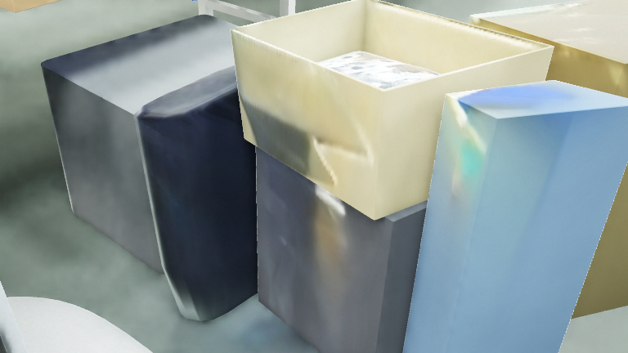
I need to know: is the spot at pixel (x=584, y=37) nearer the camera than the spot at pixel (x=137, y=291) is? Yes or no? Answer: yes
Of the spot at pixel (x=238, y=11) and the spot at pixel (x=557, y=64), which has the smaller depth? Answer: spot at pixel (x=557, y=64)
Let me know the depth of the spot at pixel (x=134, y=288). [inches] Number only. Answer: 57.1
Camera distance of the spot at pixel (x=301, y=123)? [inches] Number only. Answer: 41.0
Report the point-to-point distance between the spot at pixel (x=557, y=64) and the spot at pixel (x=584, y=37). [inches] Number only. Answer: 3.1
